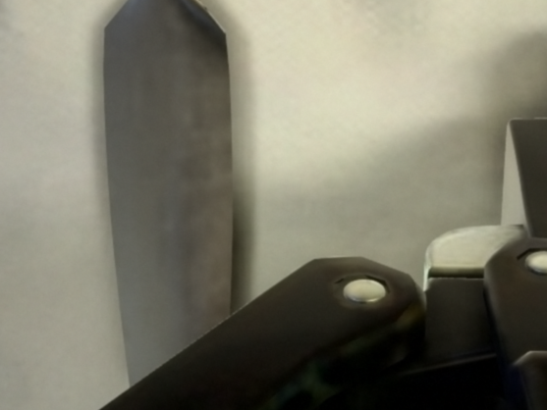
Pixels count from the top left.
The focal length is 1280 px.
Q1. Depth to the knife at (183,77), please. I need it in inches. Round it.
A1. 7 in

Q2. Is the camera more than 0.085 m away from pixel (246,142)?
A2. yes

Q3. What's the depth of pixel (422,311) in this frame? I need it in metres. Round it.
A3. 0.12 m

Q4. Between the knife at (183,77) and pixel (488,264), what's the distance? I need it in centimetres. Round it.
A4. 6 cm

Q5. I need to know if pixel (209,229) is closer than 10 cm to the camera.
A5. no

